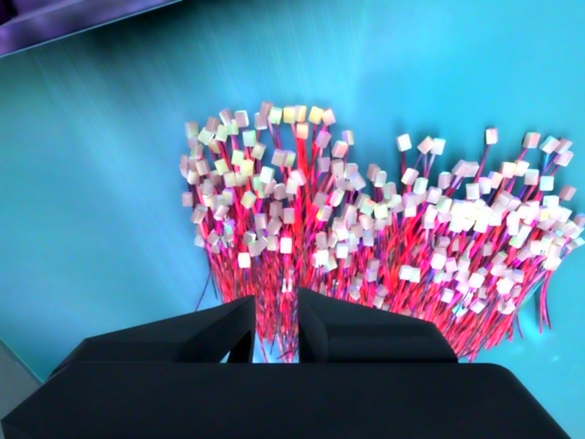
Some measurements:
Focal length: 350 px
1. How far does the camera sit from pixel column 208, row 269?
0.176 metres.
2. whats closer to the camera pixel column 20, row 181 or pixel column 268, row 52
Pixel column 268, row 52.
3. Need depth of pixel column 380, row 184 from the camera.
0.138 metres.
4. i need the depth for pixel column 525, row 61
0.128 metres.
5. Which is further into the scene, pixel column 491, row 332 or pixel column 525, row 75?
Pixel column 491, row 332.
